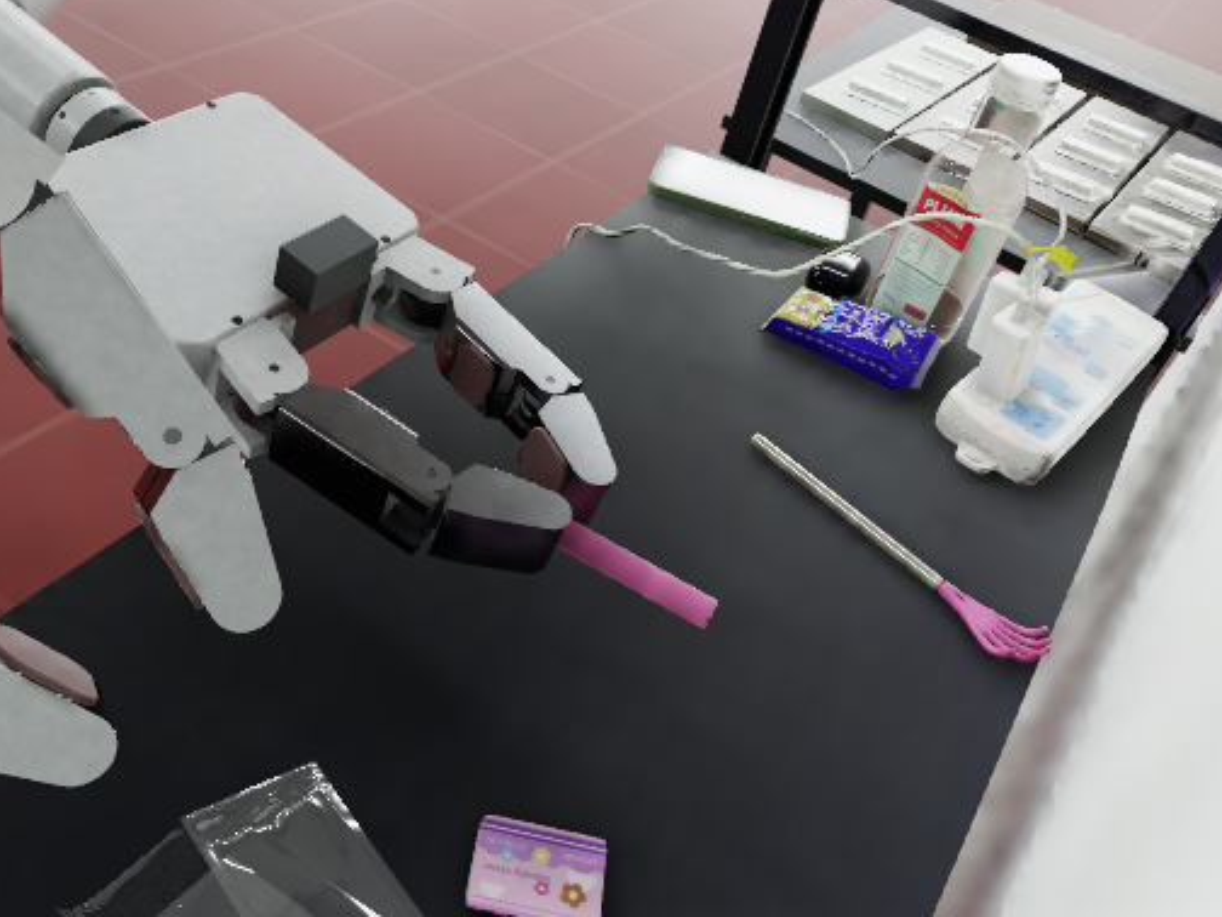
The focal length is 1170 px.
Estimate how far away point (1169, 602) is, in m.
0.608
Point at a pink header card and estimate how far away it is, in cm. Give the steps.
Location: (541, 872)
Edges: (475, 859), (603, 885)
Size in pixels = sqrt((603 - 475)^2 + (885 - 859)^2) = 131 px
Physical size ≈ 5.4 cm
Depth = focal length * physical size / size in pixels = 1170 * 5.4 / 131 = 48.2 cm
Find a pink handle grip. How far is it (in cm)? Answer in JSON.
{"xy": [578, 537], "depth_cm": 51.2}
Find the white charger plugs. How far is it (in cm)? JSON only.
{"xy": [997, 367], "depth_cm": 74.2}
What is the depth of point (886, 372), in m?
0.788
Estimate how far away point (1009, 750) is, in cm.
84.9
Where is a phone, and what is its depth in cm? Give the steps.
Location: (760, 204)
Edges: (654, 168), (847, 227)
Size in pixels = sqrt((847 - 654)^2 + (227 - 168)^2) = 202 px
Physical size ≈ 16.1 cm
Depth = focal length * physical size / size in pixels = 1170 * 16.1 / 202 = 93.3 cm
